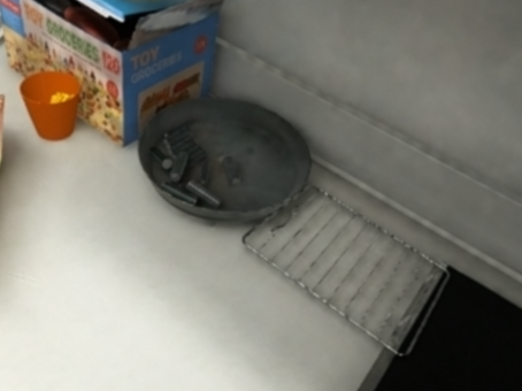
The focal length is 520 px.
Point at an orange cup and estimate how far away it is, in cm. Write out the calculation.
Location: (47, 123)
Opposite edges: (50, 71), (50, 140)
Apparent size = 140 − 71 = 69 px
Actual size ≈ 9.9 cm
Depth = focal length × actual size ÷ apparent size = 520 × 9.9 ÷ 69 = 74.6 cm
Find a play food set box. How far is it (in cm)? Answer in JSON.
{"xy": [167, 29], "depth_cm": 70.5}
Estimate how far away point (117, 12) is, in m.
0.630
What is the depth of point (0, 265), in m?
0.591
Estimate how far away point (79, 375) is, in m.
0.511
